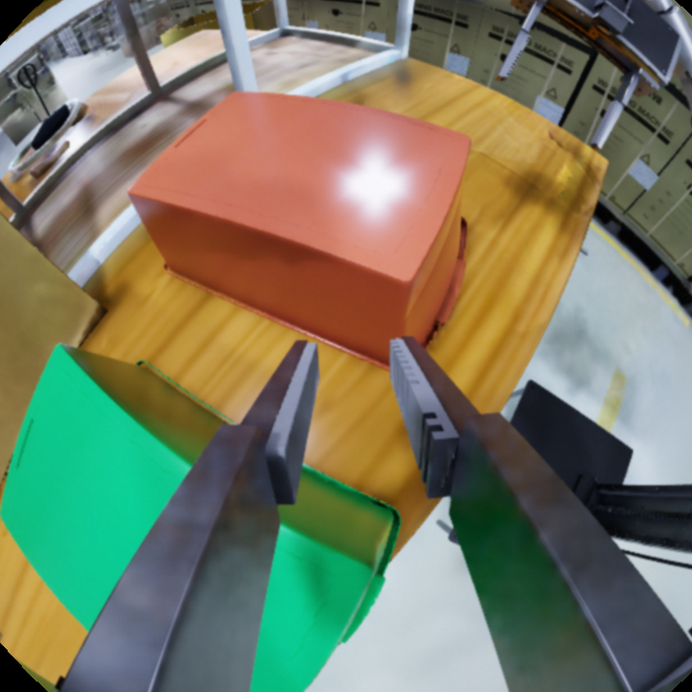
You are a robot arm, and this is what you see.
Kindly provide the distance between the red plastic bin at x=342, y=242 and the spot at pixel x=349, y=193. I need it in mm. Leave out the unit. 46
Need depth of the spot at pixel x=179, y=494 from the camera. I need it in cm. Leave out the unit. 2.8
